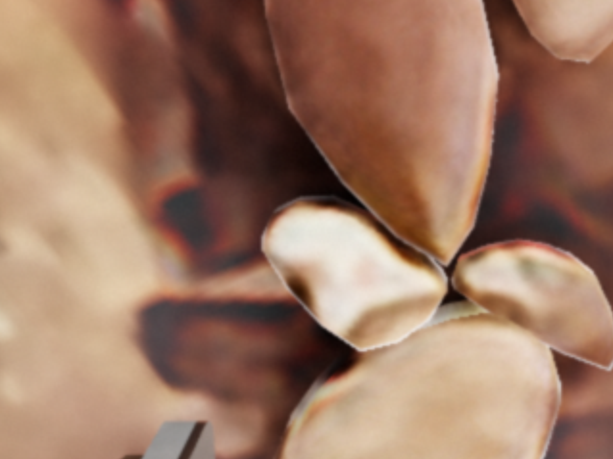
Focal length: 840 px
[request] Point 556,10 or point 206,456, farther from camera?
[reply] point 206,456
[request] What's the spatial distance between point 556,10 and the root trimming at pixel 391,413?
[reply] 68mm
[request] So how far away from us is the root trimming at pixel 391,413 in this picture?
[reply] 136mm
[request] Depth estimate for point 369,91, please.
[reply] 109mm
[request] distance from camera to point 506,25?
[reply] 114mm
